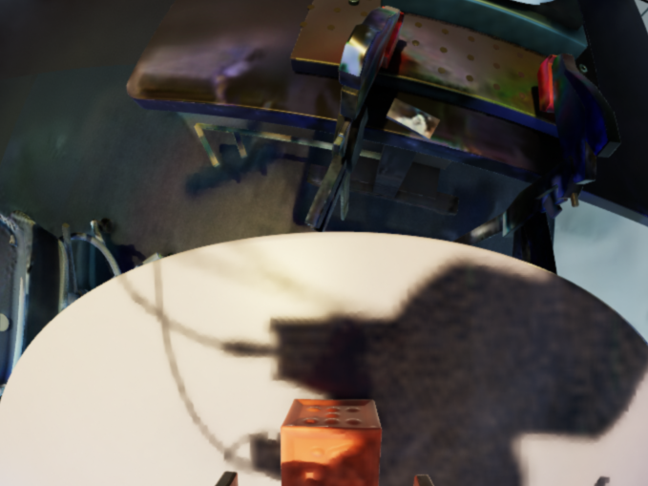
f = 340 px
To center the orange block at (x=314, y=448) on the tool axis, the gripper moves 0.6 cm left and 1.5 cm up.
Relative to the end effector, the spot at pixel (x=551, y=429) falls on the right.
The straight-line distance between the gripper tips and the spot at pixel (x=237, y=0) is 43.0 cm.
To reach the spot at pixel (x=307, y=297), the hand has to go left.
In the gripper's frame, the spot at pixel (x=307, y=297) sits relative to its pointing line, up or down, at 9.6 cm up.
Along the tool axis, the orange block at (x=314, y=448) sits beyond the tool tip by 1.0 cm.
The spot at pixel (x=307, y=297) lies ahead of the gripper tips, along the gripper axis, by 6.4 cm.
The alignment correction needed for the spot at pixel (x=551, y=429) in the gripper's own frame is 17.5 cm right and 1.7 cm down.
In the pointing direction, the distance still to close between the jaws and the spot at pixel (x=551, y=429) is 6.1 cm.
